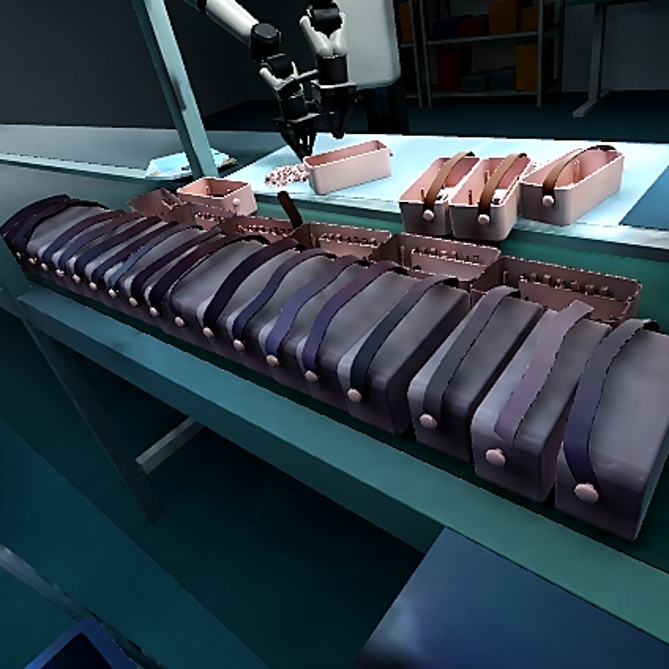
Could you estimate how far point 286,186 is from the camera? -> 1154 mm
Find the distance between the pink box at pixel 340,175 and the camera. -> 1049 mm
What is the depth value of point 164,425? -> 1738 mm
How far does point 382,594 lie from the point of view of this shot? -> 1133 mm
What depth would a depth sensor at the camera report for point 13,155? -> 2131 mm
Camera-to-point 171,330 range? -> 772 mm
